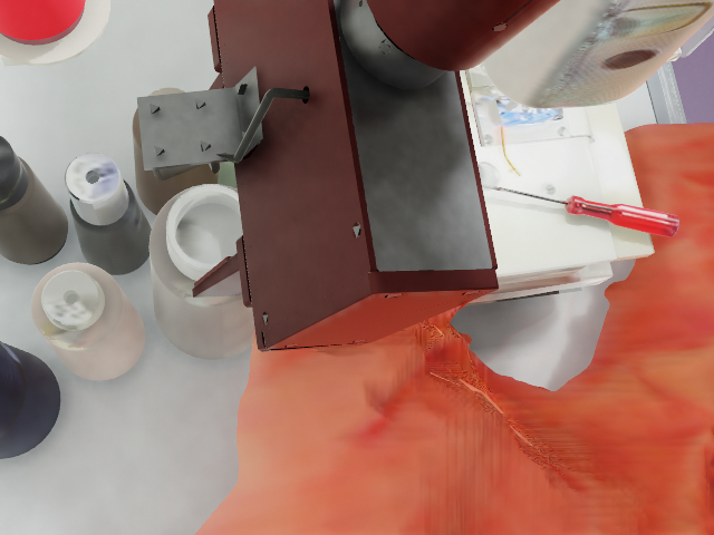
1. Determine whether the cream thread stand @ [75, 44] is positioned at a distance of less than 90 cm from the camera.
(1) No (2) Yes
2
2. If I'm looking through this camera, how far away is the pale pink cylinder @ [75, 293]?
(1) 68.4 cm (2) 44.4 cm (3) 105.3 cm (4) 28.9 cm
2
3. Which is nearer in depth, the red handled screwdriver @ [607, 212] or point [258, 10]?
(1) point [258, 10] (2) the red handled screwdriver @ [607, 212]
1
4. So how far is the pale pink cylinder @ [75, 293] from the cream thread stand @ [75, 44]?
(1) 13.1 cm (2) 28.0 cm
1
